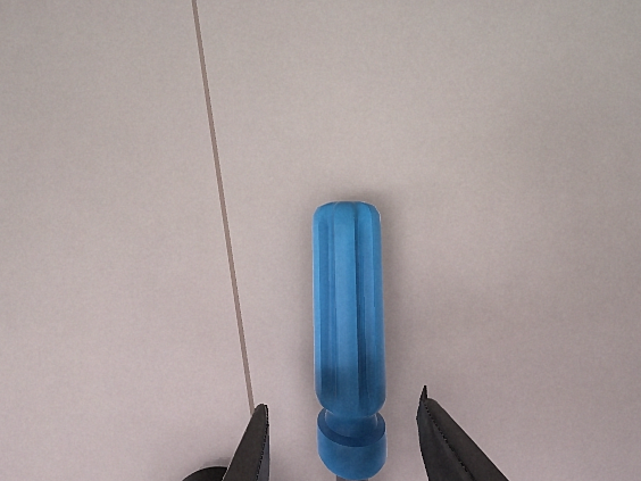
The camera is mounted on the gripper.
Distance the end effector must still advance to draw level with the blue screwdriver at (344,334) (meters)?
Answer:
approx. 0.01 m
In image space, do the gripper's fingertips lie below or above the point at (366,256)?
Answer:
below
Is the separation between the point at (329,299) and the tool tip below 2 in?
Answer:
yep
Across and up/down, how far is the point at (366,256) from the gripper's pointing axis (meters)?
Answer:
right 0.01 m, up 0.04 m
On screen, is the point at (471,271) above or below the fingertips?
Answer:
above
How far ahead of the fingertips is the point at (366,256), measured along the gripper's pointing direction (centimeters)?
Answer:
approx. 2 cm
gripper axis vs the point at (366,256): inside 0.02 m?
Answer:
nope
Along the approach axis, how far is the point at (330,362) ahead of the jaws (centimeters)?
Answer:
approx. 1 cm
